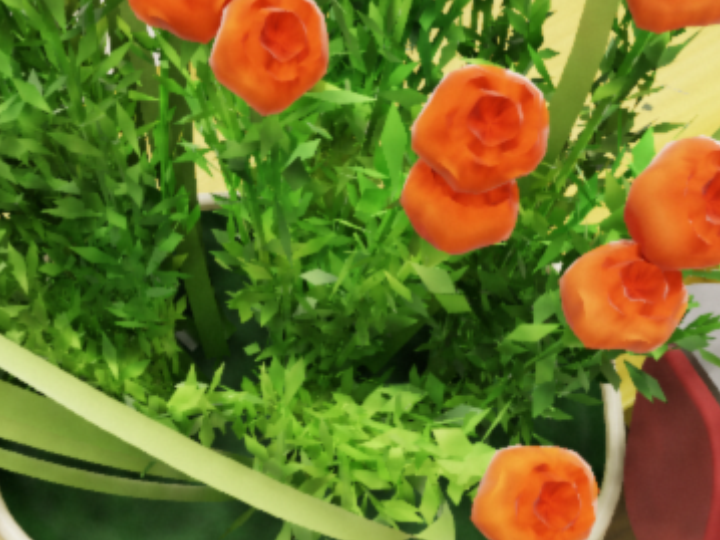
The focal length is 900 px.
The red flowered plant at x=347, y=484 has a depth from the camera of 3.4 inches.
The camera's distance to the spot at x=638, y=492 is greater than its distance to the spot at x=65, y=115 by 1.0 inches.
The range from the camera to the spot at x=93, y=141 is 3.8 inches.
Measured from the camera, the spot at x=57, y=11 is 3.2 inches away.
From the lens, the spot at x=355, y=255 is about 4.0 inches away.
The spot at x=323, y=480 appears at a camera distance of 3.4 inches.
From the lens, the spot at x=366, y=207 is about 3.3 inches away.
